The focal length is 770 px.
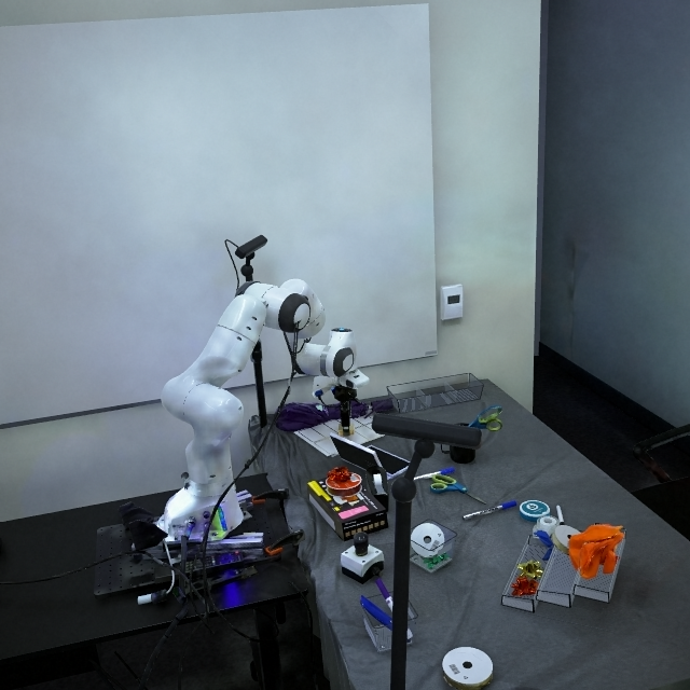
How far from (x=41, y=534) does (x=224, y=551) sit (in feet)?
1.85

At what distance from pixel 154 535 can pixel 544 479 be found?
1.11 metres

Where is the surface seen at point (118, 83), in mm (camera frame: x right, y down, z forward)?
(-680, -784, 2321)

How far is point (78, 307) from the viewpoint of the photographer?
2.49m

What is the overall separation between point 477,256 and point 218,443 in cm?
132.2

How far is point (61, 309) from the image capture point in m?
2.48

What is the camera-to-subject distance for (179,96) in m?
2.38

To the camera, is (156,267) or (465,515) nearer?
(465,515)

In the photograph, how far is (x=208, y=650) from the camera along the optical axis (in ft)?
8.84

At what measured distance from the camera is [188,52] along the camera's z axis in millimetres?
2343

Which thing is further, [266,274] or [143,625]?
[266,274]

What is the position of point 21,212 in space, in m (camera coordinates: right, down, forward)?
(-0.989, -0.403, 2.363)

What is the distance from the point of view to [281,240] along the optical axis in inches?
102.17

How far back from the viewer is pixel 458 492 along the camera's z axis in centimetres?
221.0

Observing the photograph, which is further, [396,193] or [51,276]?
[396,193]

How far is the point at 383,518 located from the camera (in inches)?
80.53

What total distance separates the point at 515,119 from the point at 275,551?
167.1 centimetres
